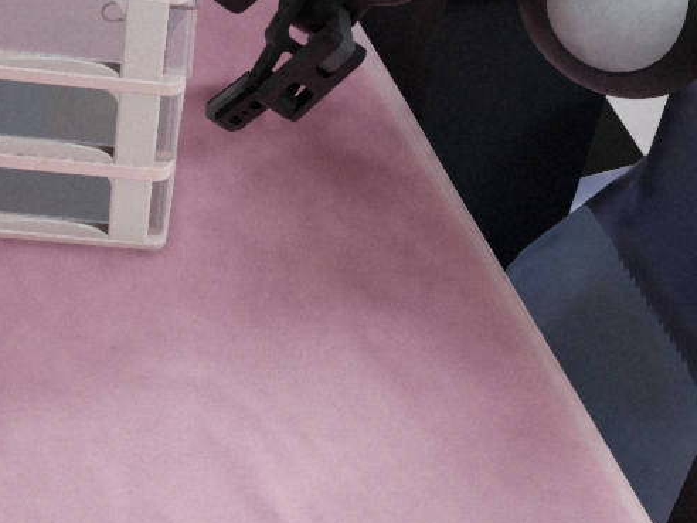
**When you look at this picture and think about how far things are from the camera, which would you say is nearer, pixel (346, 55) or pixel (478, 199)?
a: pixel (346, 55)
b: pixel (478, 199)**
a

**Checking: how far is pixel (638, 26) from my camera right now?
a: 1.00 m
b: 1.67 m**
a

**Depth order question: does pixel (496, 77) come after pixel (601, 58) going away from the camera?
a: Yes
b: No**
a

